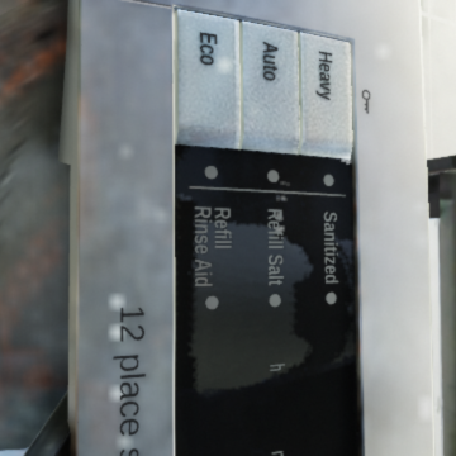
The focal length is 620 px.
[request] How much does the wrist need to advance for the fingertips to be even with the spot at pixel (354, 31) (metres)? Number only.
[reply] 0.017
[request] How much does the wrist need to advance for the fingertips to be even with the spot at pixel (416, 57) (metres)? Number only.
[reply] 0.027
[request] How much does the wrist need to advance for the fingertips to be even with the spot at pixel (317, 37) (metres)? Number only.
[reply] 0.011
[request] wrist cam: the spot at pixel (416, 57) above or below the jaws' center line, how far
I need it in metres. Number only. Use signs: + is up.
[reply] +0.082
[request] How much lateral travel brings the tool tip in line with the spot at pixel (354, 31) (metres)? Number only. Count right as positive.
[reply] +0.018
[request] To point the jaws dead-on at the spot at pixel (317, 37), how much should they move horizontally and vertically in the gripper frame (metres)? Number only. Use signs: + is right and up.
[reply] [+0.008, +0.086]
[request] Is the spot at pixel (416, 57) right of the gripper or left of it?
[reply] right
